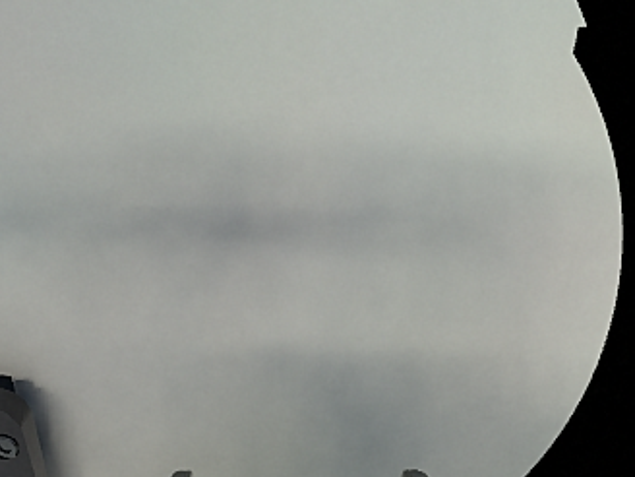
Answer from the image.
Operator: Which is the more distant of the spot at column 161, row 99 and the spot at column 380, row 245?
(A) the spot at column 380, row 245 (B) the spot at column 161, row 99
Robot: A
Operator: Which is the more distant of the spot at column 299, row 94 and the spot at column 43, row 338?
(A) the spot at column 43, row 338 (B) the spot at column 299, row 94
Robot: A
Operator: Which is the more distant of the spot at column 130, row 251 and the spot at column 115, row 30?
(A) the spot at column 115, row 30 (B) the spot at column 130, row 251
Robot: B
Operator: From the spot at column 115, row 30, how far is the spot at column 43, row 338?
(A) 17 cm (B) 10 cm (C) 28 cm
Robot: B
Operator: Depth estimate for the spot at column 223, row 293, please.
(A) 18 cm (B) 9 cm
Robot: A
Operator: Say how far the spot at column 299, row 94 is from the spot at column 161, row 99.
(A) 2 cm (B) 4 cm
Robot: B
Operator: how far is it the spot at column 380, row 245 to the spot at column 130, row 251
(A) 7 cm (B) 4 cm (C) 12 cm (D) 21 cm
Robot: A
